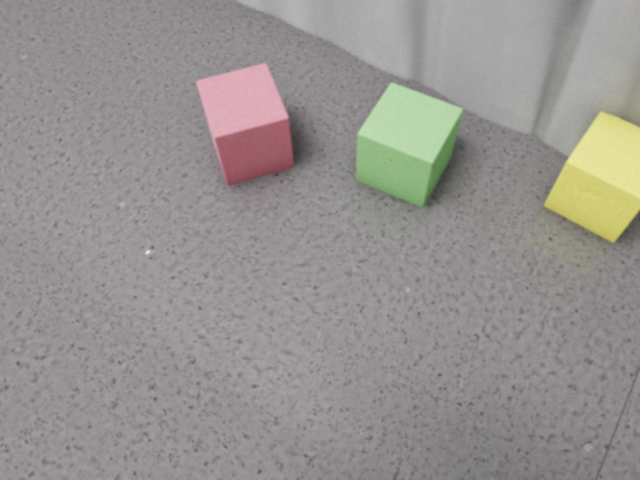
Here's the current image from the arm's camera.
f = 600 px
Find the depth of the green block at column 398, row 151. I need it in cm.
That's 39.1cm.

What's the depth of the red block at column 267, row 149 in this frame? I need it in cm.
Around 42.2cm.

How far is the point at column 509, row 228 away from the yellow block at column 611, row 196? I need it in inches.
2.7in or so.

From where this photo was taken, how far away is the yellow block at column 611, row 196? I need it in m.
0.378m.

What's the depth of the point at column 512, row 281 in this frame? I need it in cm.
About 39.6cm.

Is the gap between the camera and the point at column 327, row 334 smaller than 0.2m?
No

